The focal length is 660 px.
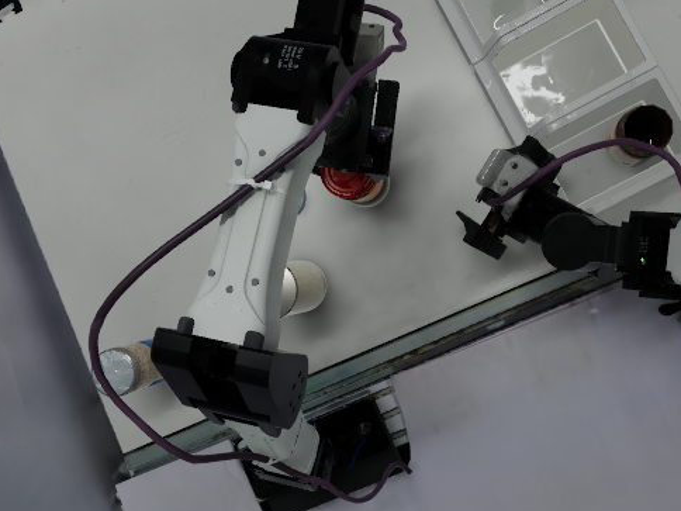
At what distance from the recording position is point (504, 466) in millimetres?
855

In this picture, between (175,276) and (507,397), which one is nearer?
(507,397)

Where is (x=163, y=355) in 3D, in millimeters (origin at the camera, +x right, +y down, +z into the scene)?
(-126, 72, 479)

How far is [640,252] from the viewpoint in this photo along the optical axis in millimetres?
650

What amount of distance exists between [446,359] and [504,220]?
0.813 feet

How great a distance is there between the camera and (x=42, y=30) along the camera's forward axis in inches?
39.63

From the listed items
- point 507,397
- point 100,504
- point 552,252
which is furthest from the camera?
point 100,504

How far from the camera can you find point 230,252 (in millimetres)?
484

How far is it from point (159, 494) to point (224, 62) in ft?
2.052

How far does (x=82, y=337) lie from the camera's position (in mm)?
988

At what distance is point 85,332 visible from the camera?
38.85 inches

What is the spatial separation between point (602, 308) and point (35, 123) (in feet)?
2.809

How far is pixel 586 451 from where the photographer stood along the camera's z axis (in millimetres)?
834

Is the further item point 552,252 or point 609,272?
point 609,272

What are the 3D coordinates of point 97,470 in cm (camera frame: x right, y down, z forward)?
(-34.8, 31.0, 96.5)

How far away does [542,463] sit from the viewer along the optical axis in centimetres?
84.5

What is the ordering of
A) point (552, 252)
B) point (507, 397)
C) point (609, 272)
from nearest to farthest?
point (552, 252), point (609, 272), point (507, 397)

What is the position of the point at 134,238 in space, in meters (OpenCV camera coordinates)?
(-0.298, -0.024, 0.972)

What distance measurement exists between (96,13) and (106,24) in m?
0.024

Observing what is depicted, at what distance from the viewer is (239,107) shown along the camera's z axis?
500mm

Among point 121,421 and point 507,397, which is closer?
point 507,397

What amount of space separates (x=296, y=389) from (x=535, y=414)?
43.3 cm

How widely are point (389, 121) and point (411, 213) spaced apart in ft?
0.724
